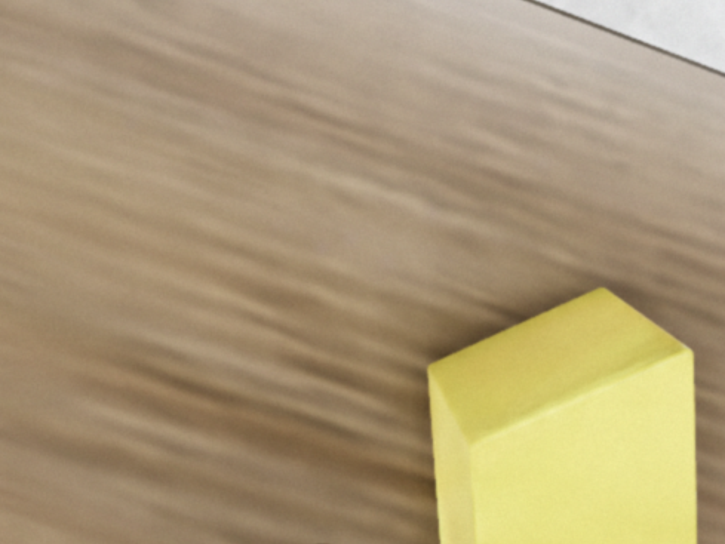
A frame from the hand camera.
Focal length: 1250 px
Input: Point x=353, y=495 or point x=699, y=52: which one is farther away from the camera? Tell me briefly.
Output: point x=699, y=52
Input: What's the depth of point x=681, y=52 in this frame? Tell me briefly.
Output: Estimated at 33.5 inches.
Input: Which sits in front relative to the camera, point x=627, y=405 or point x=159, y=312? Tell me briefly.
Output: Point x=627, y=405.
